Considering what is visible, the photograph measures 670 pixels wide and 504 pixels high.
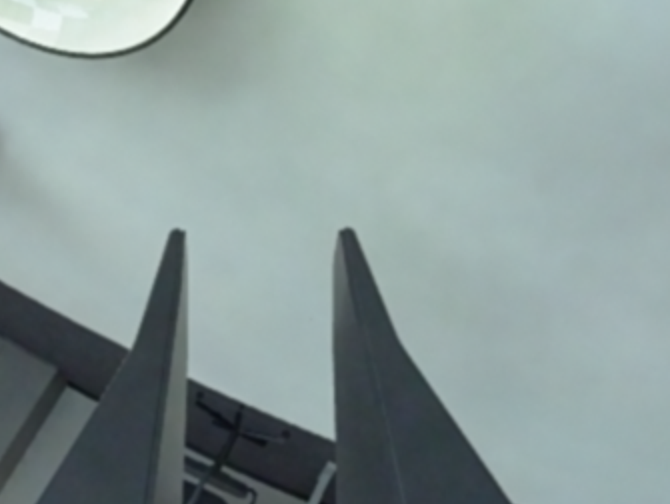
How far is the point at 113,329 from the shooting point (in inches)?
27.40

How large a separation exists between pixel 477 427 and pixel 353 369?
0.431m

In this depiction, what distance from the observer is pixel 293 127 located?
0.951 ft

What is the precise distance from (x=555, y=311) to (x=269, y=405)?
0.415 m

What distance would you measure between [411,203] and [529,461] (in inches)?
13.76

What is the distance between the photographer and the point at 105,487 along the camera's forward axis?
9.2 cm

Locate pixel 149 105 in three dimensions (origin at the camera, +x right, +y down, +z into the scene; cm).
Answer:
(-9.2, -7.2, 31.6)

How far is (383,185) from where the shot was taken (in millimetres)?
302

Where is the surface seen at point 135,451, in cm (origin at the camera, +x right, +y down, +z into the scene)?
(-2.9, 3.2, 9.7)

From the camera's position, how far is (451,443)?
4.11 inches

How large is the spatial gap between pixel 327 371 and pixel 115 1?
363 mm

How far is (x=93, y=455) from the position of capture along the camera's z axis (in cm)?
9.5

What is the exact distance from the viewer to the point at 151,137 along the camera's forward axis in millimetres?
340

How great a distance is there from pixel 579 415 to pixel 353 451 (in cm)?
36.2

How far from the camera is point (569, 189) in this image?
0.852 ft

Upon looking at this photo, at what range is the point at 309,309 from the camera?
44.5 cm

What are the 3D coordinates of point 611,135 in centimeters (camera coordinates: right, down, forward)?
(10.2, -3.8, 22.8)

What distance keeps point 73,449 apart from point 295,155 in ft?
0.742
